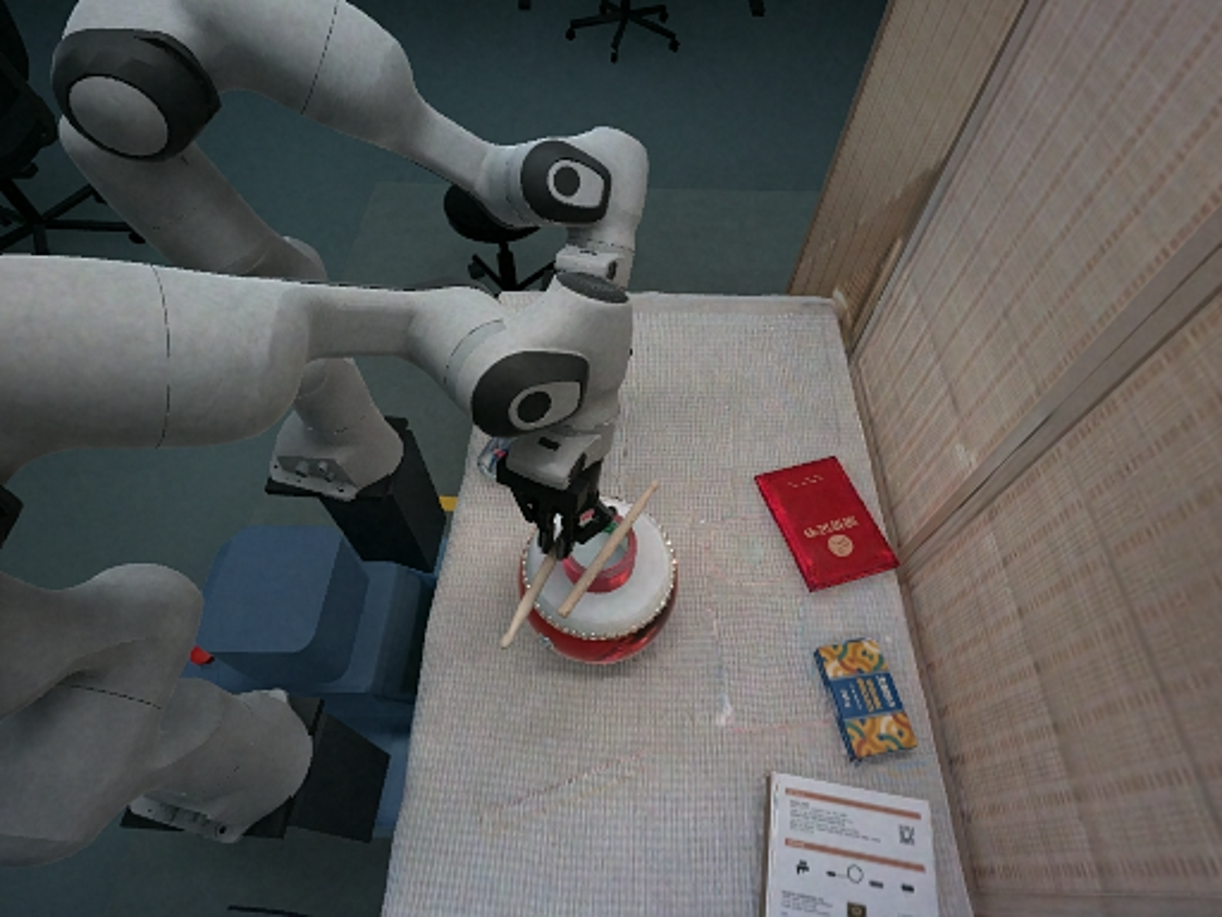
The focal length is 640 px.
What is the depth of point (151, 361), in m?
0.347
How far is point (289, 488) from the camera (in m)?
1.093
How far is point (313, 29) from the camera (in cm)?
56.1
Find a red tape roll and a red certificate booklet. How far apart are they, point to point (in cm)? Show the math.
Red tape roll: at (621, 576), depth ~ 85.2 cm
Red certificate booklet: at (829, 548), depth ~ 104.4 cm
Gap in the image plane ~ 34.1 cm
Depth gap = 104.4 - 85.2 = 19.2 cm
Straight-line distance = sqrt(gap in the image plane**2 + depth gap**2) = sqrt(34.1**2 + 19.2**2) = 39.1 cm
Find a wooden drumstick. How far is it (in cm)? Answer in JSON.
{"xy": [531, 600], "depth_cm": 74.9}
